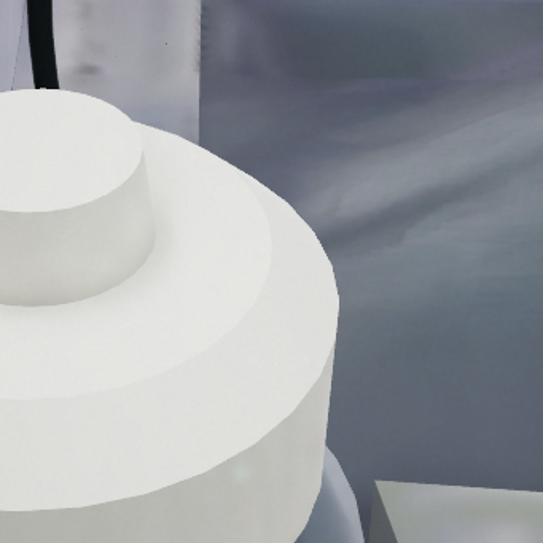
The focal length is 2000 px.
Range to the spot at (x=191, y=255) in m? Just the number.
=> 0.309
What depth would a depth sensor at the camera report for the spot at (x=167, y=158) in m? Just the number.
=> 0.330
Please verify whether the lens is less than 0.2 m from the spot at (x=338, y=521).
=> No.
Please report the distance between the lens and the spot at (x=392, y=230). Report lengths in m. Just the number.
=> 0.628
